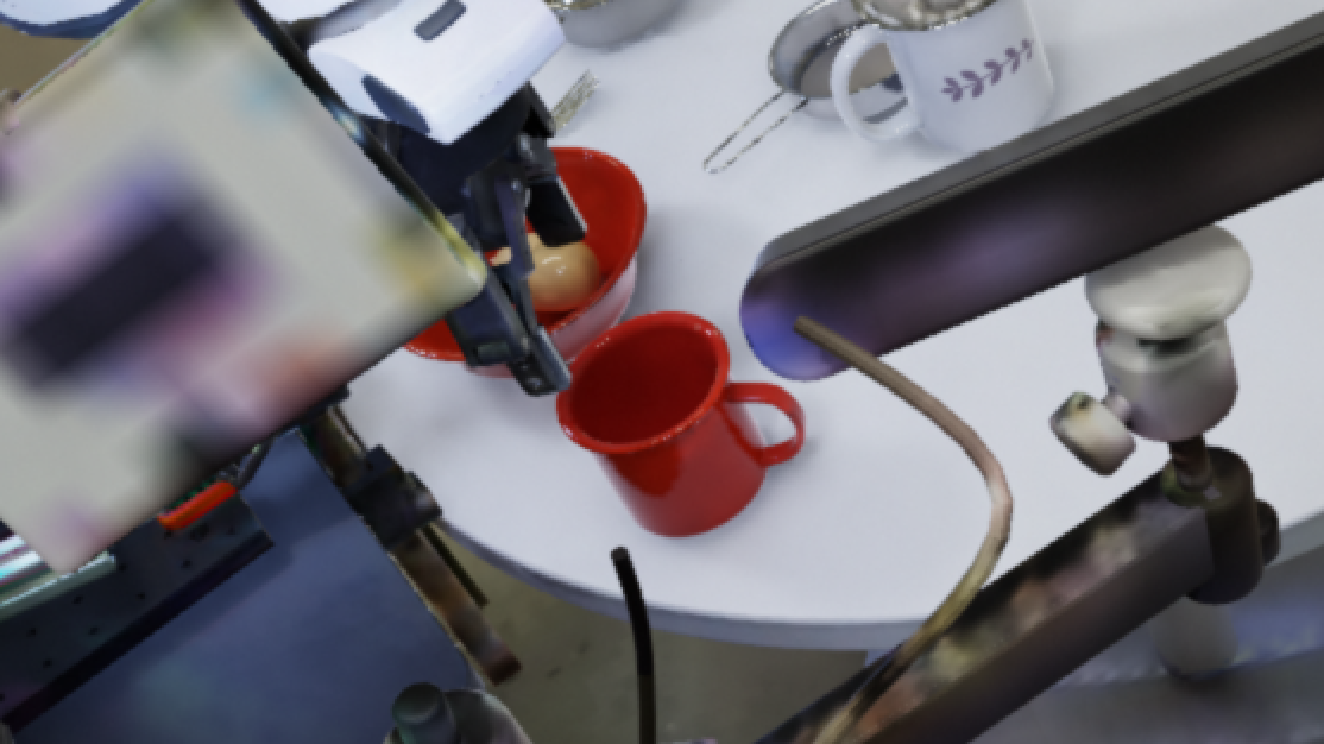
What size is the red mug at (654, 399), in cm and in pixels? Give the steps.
Real size ≈ 11.4 cm
Endpoints: (594, 339), (753, 499)
Size in pixels = √((753 - 594)² + (499 - 339)²) = 226 px
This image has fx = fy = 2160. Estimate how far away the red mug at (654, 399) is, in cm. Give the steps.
Distance from the camera = focal length × real size / size in pixels = 2160 × 11.4 / 226 = 109.0 cm
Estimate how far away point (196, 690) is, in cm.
97.2
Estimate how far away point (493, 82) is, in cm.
78.8
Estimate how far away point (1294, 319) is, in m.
1.065
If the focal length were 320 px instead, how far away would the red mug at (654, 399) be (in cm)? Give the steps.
Distance from the camera = focal length × real size / size in pixels = 320 × 11.4 / 226 = 16.1 cm
